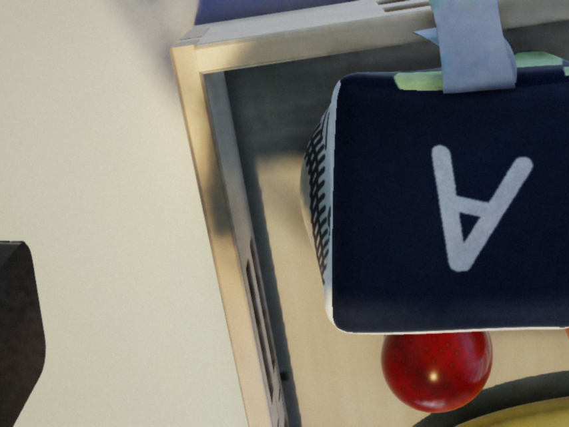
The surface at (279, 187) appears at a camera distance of 28.1 centimeters.
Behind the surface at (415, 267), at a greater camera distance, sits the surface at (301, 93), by 6.2 centimeters.
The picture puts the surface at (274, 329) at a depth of 30.5 centimeters.
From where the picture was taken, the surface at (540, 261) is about 20.4 centimeters away.
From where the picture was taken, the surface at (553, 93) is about 18.9 centimeters away.
